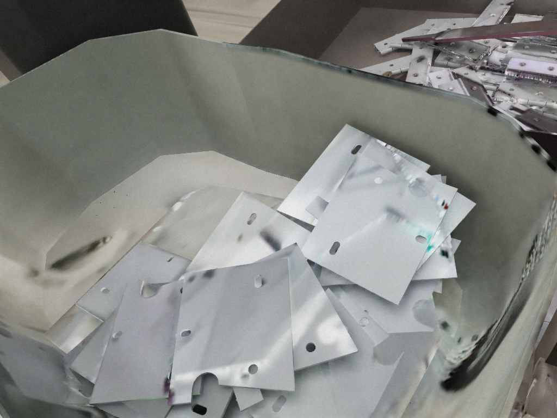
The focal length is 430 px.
Question: Which one's further back, the spot at (136, 210) or the loose silver plate at (338, 164)?
Answer: The spot at (136, 210).

Question: Which one's further back, the spot at (137, 283) or the spot at (150, 386)?
Answer: The spot at (137, 283).

Question: Which one's further back, the spot at (48, 392) or the spot at (276, 231)?
Answer: The spot at (276, 231).

Question: please estimate depth for the spot at (236, 295)
Answer in cm.
Answer: 21.8 cm.

Question: From the spot at (276, 231), how far is the loose silver plate at (338, 164)? Answer in cm.
Answer: 5.3 cm.

Question: From where this photo was taken, how far away is the spot at (295, 262)? Answer in cm.
Answer: 22.5 cm.

Question: Taking depth into account, what's the distance between the spot at (295, 262) and the spot at (48, 392)? Answer in cm.
Answer: 12.9 cm.

